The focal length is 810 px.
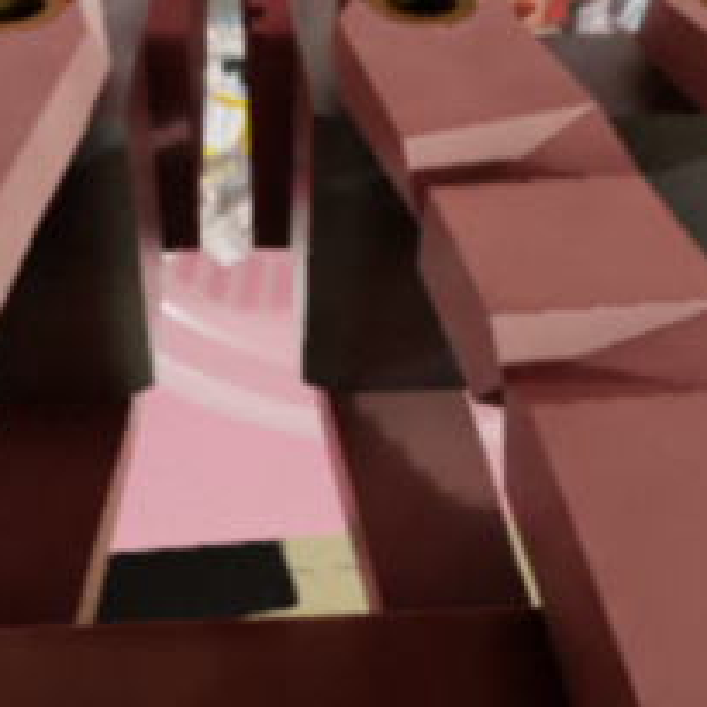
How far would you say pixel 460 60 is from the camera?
0.038 metres

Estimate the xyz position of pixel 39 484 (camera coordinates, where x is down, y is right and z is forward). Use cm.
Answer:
(0.8, -2.0, 5.2)

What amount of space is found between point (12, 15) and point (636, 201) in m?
0.034

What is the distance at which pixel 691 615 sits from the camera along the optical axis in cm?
2.1

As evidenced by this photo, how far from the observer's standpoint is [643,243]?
0.096ft

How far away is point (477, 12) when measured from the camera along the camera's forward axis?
0.137 ft

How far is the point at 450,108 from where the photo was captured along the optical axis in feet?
0.114

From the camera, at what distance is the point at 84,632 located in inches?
0.94

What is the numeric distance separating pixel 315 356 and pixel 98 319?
0.048 ft

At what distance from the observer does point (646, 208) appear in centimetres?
3.1

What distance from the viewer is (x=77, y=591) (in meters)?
0.048

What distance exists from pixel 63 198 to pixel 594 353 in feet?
0.098

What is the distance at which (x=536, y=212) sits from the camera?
0.030 meters

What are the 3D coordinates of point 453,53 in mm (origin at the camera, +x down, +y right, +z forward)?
(-15, 5, 38)

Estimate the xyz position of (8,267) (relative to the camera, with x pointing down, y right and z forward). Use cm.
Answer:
(-0.3, -1.3, 3.1)
